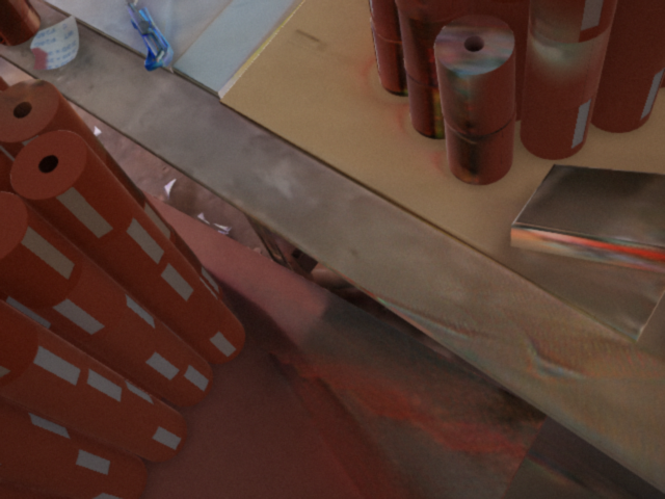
What's the camera depth reading for the orange-red cylinder at (x=38, y=466)? -> 0.786 metres
Using depth, how far is the orange-red cylinder at (x=38, y=466) from the spot at pixel (x=96, y=244)? -> 0.266 metres
Which is at less depth: the reddish-brown cylinder at (x=470, y=56) or the spot at pixel (x=418, y=210)? -> the reddish-brown cylinder at (x=470, y=56)
distance camera the spot at pixel (x=535, y=252) -> 0.798 metres
